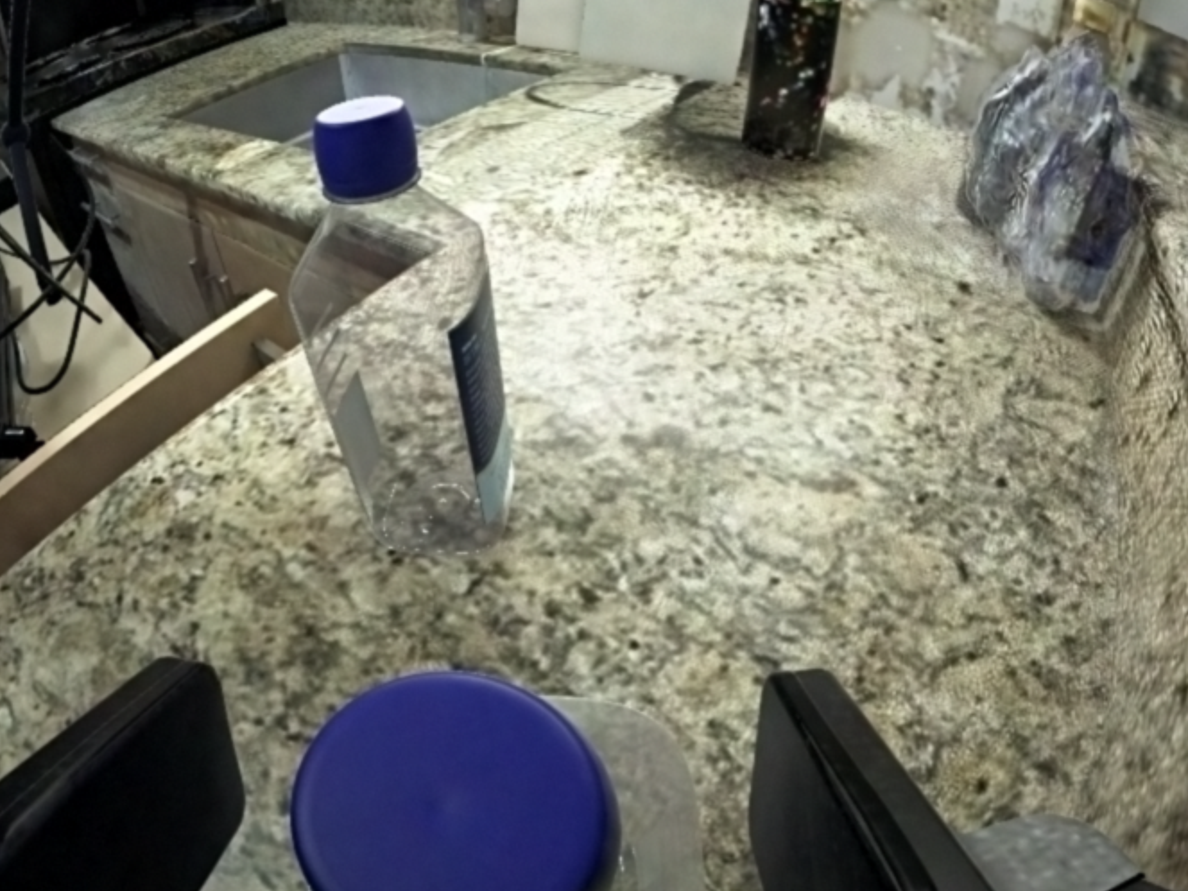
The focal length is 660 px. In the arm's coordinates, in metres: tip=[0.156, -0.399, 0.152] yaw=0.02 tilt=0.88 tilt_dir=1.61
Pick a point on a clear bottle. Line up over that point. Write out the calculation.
Clear bottle: at (439, 492)
Spot straight below the gripper: (548, 874)
Error right in the picture ≈ -0.039 m
Error up in the picture ≈ 0.130 m
Picture right, in the arm's axes = (cos(yaw), sin(yaw)) = (cos(0.02), sin(0.02)) = (1.000, 0.020)
Picture up, in the arm's axes = (-sin(yaw), cos(yaw)) = (-0.020, 1.000)
Move = error right × picture right + error up × picture up = -0.039 × (1.000, 0.020) + 0.130 × (-0.020, 1.000) = (-0.042, 0.129) m
Goal = tip + move = (0.156, -0.399) + (-0.042, 0.129) = (0.114, -0.270) m
Distance to move = √((-0.042)² + 0.129²) = 0.136 m
Already lined up (within 0.02 m)? 0.136 ≥ 0.02, so no
